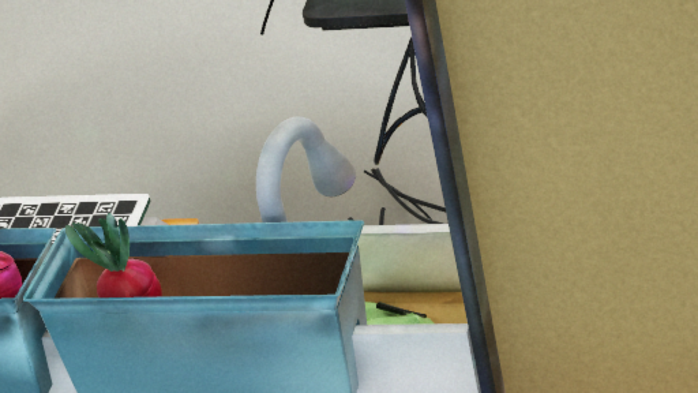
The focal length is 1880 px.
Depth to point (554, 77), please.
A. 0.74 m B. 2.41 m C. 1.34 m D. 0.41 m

C

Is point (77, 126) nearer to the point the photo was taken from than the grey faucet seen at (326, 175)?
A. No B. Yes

A

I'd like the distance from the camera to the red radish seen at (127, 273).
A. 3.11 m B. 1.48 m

B

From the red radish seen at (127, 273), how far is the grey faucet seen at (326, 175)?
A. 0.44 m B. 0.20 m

B

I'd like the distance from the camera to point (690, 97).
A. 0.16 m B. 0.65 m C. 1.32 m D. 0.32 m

C

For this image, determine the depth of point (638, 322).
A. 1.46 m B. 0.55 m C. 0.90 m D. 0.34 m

A

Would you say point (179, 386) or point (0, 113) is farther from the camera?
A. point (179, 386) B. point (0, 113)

B

